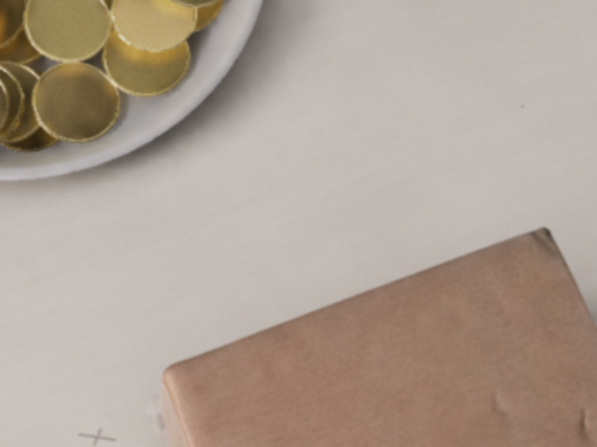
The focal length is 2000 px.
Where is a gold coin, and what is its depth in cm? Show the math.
Location: (82, 15)
Edges: (24, 22), (111, 22)
Apparent size = 111 - 24 = 87 px
Real size ≈ 3.3 cm
Distance from the camera = focal length · real size / apparent size = 2000 · 3.3 / 87 = 75.9 cm
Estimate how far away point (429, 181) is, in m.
0.764
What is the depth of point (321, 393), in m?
0.622
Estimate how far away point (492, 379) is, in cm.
62.6
